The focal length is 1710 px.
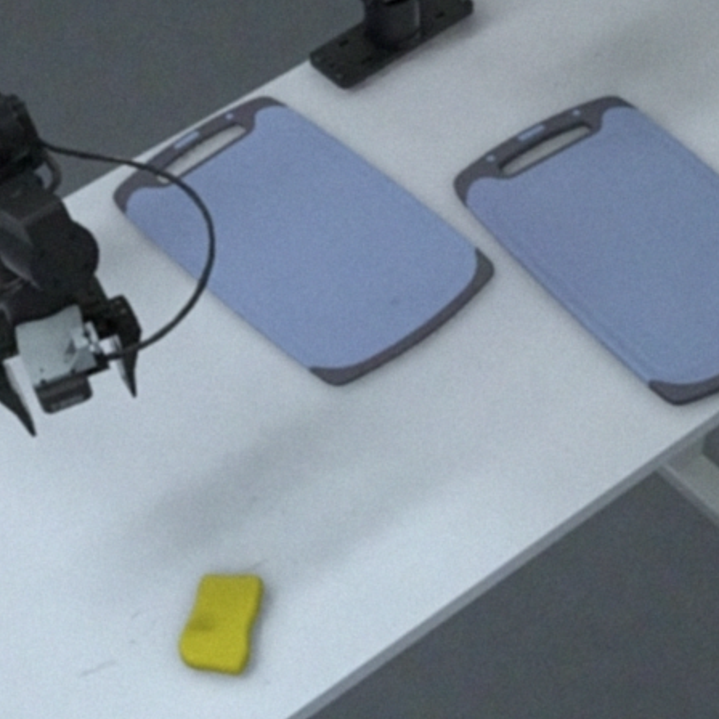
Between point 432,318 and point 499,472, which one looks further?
point 432,318

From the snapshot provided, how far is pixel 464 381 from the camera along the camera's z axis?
1692mm

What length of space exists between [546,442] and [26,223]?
0.600 meters

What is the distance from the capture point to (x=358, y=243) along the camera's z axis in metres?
1.806

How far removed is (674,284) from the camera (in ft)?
5.679

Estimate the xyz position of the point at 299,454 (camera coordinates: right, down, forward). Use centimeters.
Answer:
(-5.8, 9.2, 164.7)

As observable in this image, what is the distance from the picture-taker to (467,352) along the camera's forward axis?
171.5 cm

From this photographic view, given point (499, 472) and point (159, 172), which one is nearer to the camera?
point (159, 172)

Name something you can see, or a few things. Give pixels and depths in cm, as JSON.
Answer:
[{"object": "blue cutting board", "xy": [657, 259], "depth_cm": 175.4}, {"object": "yellow sponge", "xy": [225, 633], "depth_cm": 150.2}]

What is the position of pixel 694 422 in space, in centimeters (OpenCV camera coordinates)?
(32.1, 6.1, 164.1)

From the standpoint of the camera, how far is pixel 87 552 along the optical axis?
1.590 m

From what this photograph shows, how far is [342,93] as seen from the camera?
1.968 metres

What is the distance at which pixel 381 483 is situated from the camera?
1619 mm

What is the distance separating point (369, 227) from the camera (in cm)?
182.0

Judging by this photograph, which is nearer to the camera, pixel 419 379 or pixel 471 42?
pixel 419 379

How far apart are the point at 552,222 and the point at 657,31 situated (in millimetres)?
339

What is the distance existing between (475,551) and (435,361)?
22.9 cm

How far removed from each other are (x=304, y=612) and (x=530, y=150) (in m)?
0.623
